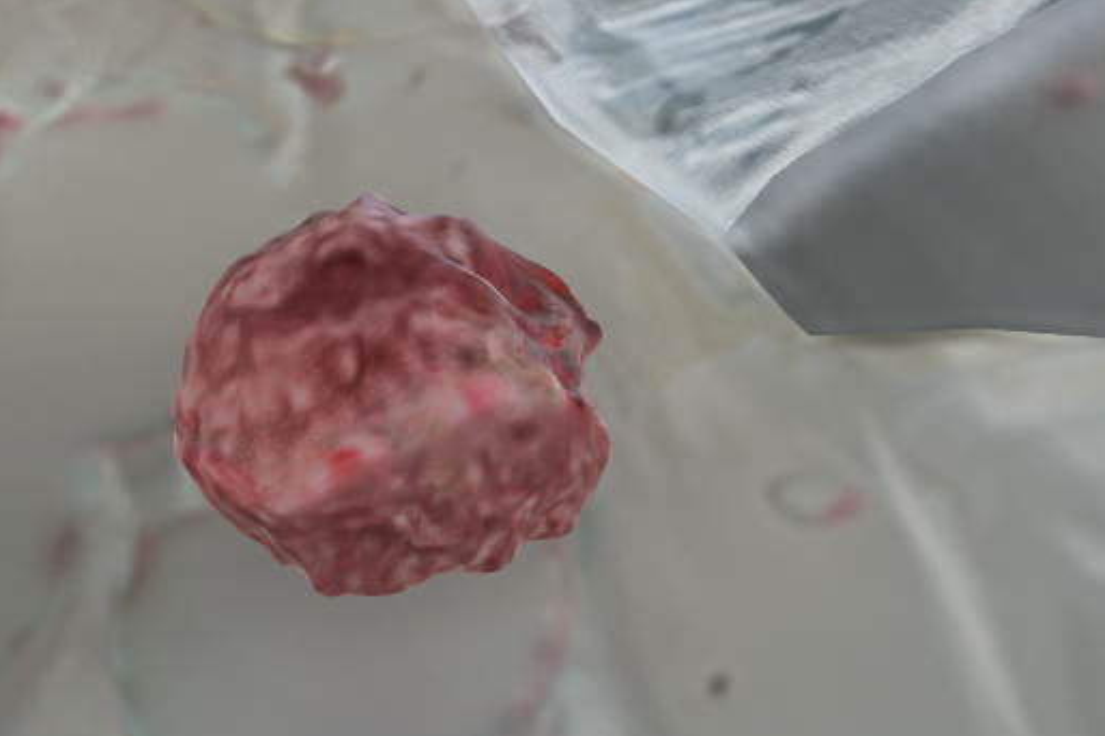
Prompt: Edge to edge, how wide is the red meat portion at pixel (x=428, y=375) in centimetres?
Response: about 7.9 cm

